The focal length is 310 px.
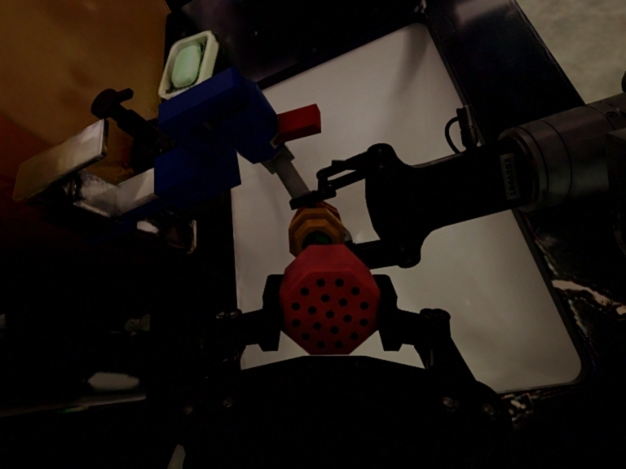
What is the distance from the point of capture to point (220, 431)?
78 millimetres

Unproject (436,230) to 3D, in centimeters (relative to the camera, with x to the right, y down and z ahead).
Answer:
(17.4, -0.5, 44.1)

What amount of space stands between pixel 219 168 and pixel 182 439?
0.226 meters

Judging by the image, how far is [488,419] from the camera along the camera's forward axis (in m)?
0.081

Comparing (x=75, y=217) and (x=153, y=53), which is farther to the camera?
(x=153, y=53)

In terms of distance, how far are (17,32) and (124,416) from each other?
58.2cm

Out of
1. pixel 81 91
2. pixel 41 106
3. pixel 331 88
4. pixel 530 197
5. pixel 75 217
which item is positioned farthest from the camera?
pixel 331 88

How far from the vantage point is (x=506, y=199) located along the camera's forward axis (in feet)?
0.671

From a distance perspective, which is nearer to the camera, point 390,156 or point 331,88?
point 390,156

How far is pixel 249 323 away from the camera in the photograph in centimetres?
12.4

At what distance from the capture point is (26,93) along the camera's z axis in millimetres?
312

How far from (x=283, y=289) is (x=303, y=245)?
2.76 inches

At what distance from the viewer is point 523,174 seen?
196mm

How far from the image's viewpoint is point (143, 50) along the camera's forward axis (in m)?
0.528

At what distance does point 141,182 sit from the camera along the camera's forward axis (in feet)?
0.987

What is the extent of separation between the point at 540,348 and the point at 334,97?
413 mm

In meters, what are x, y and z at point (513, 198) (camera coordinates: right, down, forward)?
(0.130, -0.024, 0.204)
